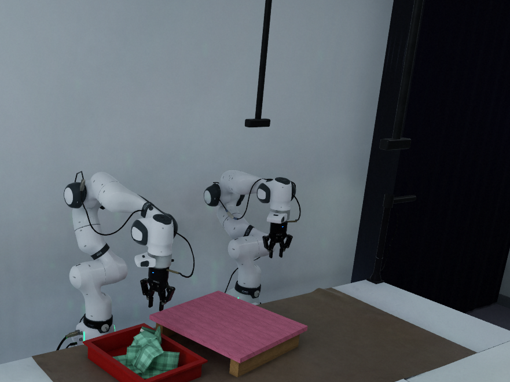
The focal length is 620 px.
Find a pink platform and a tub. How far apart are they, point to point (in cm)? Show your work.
Pink platform: pixel (264, 330), depth ≈ 243.9 cm
Tub: pixel (104, 360), depth ≈ 225.9 cm
Gap in the image plane ≈ 61.9 cm
Depth gap = 243.9 − 225.9 = 18.0 cm
Distance = √(gap in the image plane² + depth gap²) = √(61.9² + 18.0²) = 64.5 cm
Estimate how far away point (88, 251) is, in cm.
254.1
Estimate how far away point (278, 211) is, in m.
2.675
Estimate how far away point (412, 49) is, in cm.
159.9
